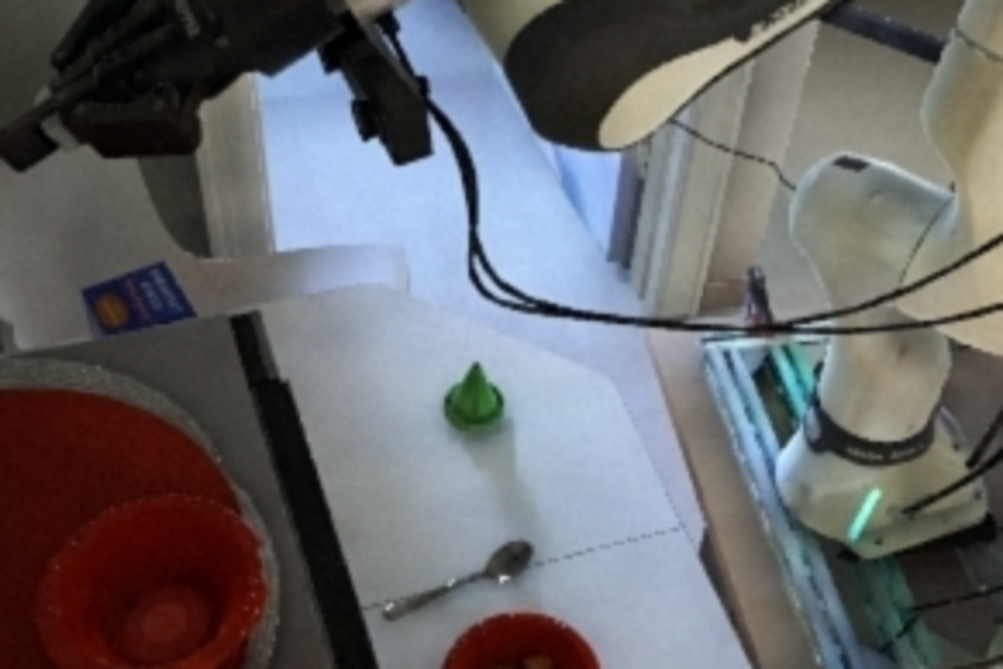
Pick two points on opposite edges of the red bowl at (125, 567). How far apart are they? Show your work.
True size ≈ 14.8 cm
Edges: (38, 594), (267, 594)
Apparent size = 267 − 38 = 229 px
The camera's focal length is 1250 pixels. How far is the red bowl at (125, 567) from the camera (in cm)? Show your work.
Depth = focal length × true size ÷ apparent size = 1250 × 14.8 ÷ 229 = 80.8 cm
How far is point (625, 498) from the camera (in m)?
1.368
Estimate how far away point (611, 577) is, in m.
1.297
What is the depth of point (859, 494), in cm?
123.2
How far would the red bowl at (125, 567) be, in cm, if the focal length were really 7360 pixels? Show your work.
Depth = focal length × true size ÷ apparent size = 7360 × 14.8 ÷ 229 = 475.7 cm
